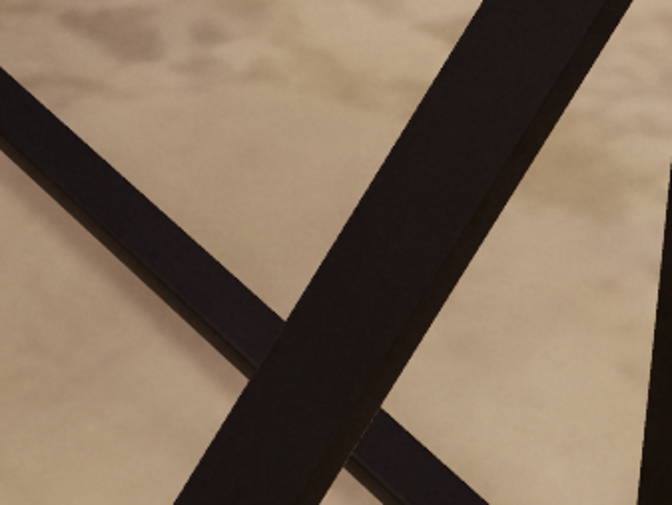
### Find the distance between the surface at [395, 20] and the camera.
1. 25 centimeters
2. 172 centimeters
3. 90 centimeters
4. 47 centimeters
4.

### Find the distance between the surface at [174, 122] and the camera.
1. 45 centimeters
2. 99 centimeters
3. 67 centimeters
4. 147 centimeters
1.

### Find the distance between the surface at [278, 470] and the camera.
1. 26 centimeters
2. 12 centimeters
1.

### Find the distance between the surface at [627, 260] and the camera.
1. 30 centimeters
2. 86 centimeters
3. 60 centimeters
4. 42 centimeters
4.

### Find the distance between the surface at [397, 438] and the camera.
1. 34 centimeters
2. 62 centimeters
1.

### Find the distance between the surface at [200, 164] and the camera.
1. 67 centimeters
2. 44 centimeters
2.

